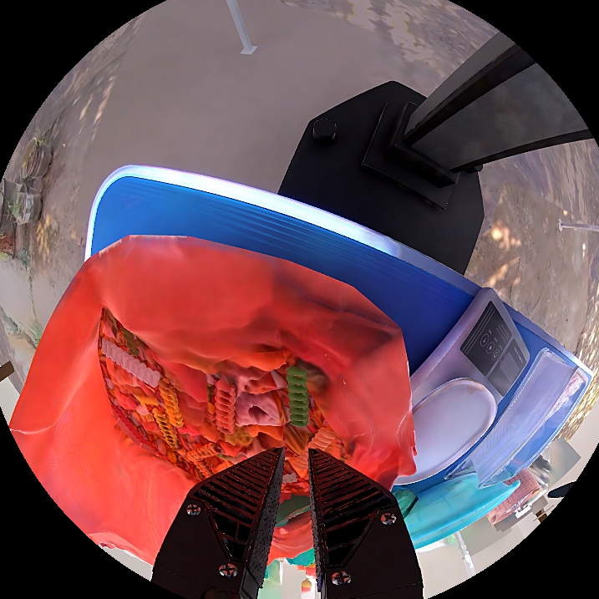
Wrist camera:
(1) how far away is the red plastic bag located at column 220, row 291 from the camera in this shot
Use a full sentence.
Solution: The red plastic bag located at column 220, row 291 sits 9.5 cm from the camera.
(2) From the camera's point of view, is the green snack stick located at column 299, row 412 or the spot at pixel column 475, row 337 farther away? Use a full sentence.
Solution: Depth comparison of the spot at pixel column 475, row 337 and the green snack stick located at column 299, row 412: the farther is the spot at pixel column 475, row 337.
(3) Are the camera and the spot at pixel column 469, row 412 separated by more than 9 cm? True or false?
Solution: true
